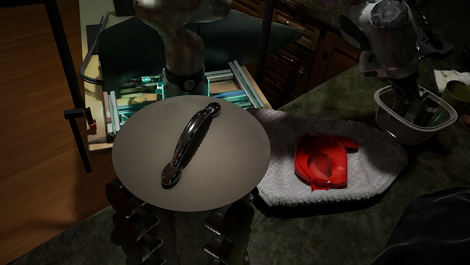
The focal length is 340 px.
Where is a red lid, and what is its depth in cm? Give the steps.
Pixel: (324, 169)
Endpoints: (294, 159), (347, 167)
Span in the image = sqrt((347 - 294)^2 + (167 - 159)^2) = 54 px
Physical span ≈ 12.5 cm
Distance from the camera = focal length * physical span / span in the image = 340 * 12.5 / 54 = 78.7 cm
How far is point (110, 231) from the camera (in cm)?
66.6
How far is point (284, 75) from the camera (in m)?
1.85
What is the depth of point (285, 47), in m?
1.76
